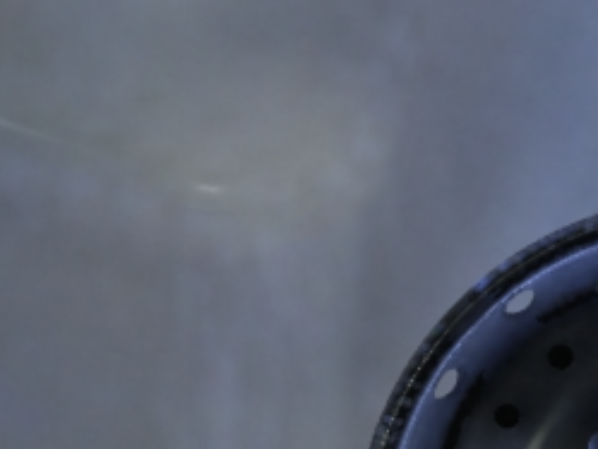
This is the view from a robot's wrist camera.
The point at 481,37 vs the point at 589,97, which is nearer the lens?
the point at 589,97
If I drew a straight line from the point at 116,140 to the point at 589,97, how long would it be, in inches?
7.8 inches
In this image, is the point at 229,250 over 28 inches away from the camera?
no
